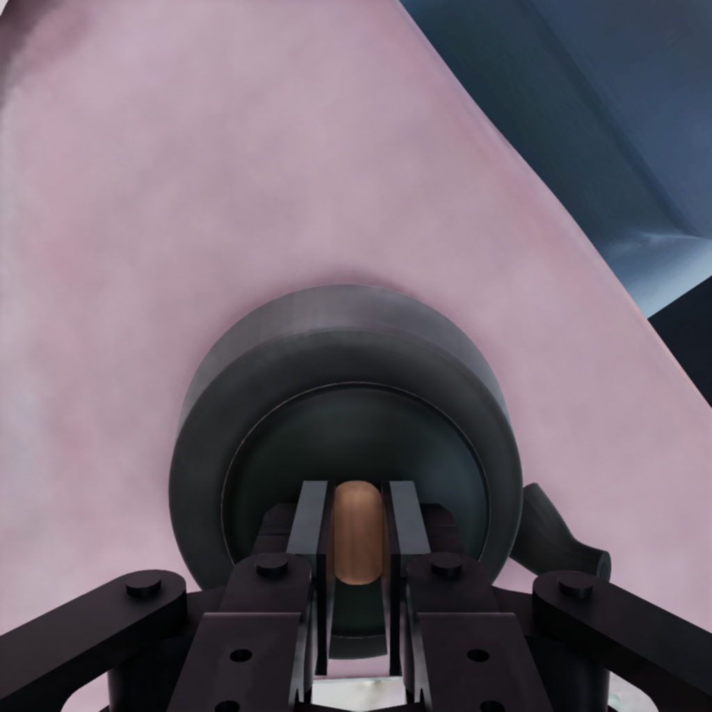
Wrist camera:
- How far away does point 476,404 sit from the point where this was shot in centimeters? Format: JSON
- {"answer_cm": 17.5}
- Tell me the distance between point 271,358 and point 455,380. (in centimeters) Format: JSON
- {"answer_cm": 4.4}
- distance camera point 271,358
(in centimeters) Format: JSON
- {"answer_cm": 17.2}
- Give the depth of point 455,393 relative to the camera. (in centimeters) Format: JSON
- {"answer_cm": 17.4}
